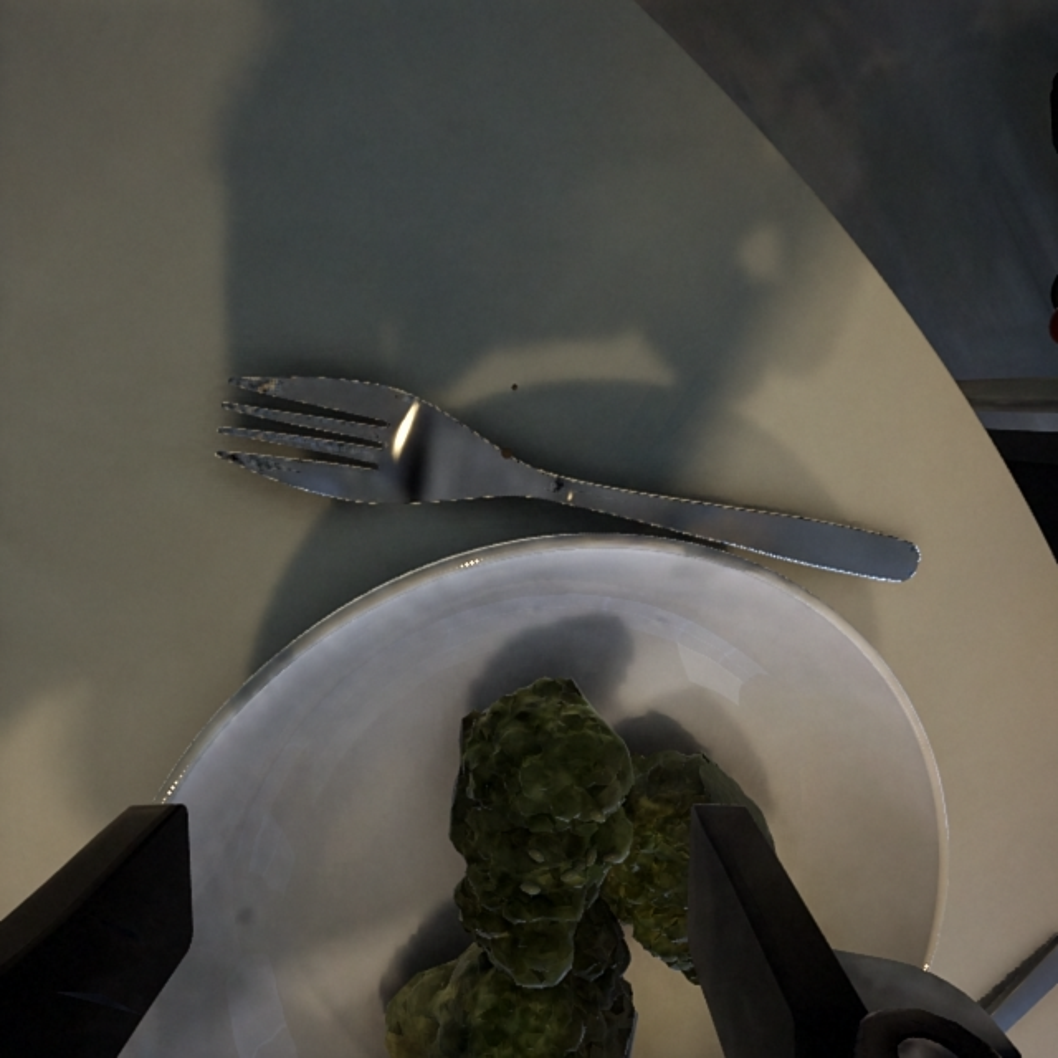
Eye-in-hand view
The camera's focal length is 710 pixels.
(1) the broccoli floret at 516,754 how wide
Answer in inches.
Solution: 1.6 in
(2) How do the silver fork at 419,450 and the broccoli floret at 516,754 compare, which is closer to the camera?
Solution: the broccoli floret
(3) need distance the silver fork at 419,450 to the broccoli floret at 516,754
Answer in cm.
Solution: 7.5 cm
